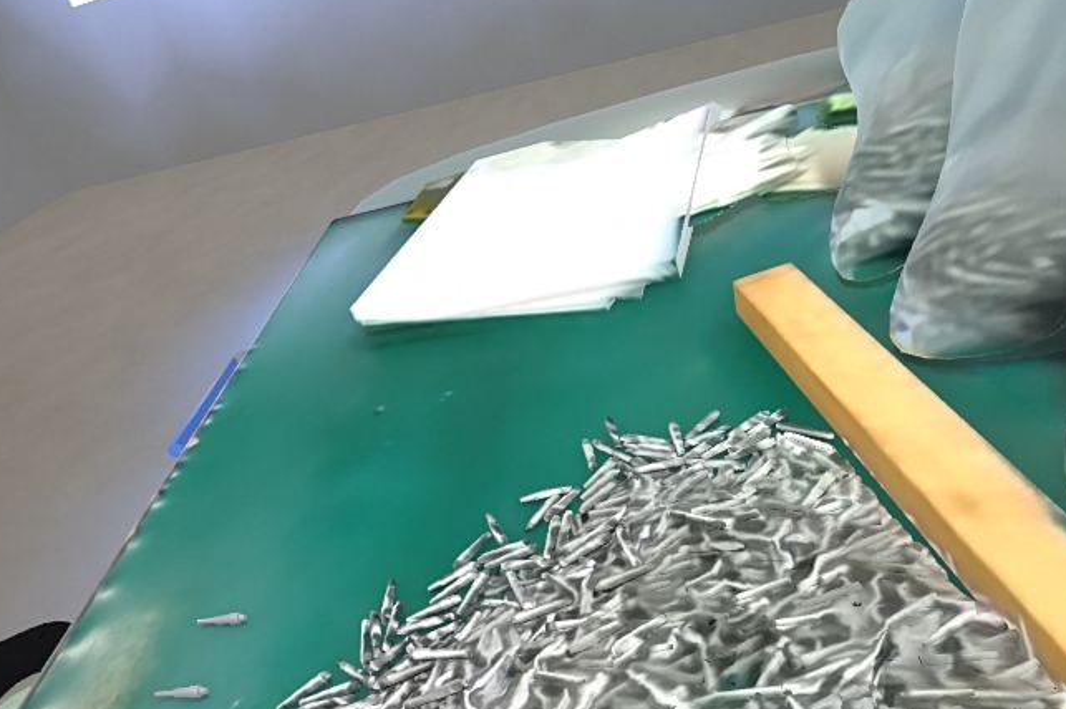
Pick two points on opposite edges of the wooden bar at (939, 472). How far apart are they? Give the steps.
Actual size ≈ 4.2 cm
Opposite edges: (899, 508), (981, 436)
Size in the image = √((981 − 899)² + (508 − 436)²) = 109 px
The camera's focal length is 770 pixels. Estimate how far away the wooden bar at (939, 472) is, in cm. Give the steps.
Depth = focal length × actual size ÷ size in the image = 770 × 4.2 ÷ 109 = 29.7 cm
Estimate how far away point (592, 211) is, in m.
0.622
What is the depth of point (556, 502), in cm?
37.5
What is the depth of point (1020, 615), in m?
0.251
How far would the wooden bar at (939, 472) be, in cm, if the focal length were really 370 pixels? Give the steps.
Depth = focal length × actual size ÷ size in the image = 370 × 4.2 ÷ 109 = 14.3 cm
